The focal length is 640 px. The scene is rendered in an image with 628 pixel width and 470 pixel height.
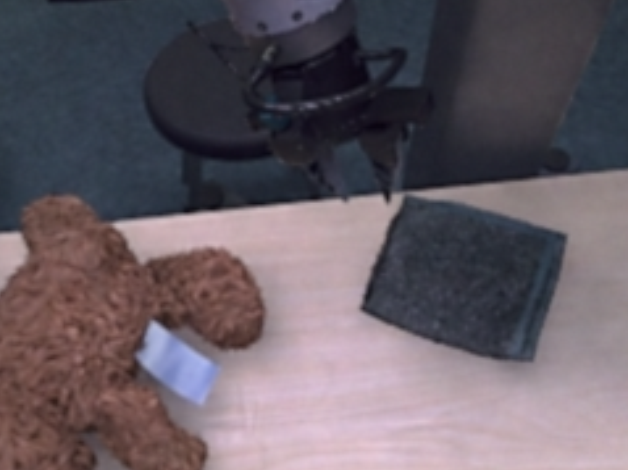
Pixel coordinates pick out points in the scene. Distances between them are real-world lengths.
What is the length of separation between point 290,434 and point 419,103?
0.902 feet

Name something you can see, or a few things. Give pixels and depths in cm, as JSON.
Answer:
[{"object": "grey folded cloth", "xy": [495, 271], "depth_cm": 61.8}]

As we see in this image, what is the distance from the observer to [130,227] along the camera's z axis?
2.118 ft

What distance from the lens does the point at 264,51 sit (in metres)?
0.407

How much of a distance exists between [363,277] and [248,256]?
111 millimetres

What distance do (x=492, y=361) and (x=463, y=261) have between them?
0.097 m

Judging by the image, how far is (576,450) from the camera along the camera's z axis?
0.531m

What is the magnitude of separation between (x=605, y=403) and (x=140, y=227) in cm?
43.6

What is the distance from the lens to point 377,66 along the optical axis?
1747mm

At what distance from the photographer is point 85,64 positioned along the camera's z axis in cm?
175.5

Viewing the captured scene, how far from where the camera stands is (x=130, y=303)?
1.619 ft

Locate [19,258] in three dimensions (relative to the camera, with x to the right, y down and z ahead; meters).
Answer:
(-0.305, 0.024, 0.617)

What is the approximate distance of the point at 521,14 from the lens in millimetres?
577

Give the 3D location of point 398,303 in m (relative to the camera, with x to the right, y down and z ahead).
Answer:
(0.067, 0.060, 0.595)

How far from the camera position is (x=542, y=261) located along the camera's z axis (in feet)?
2.055
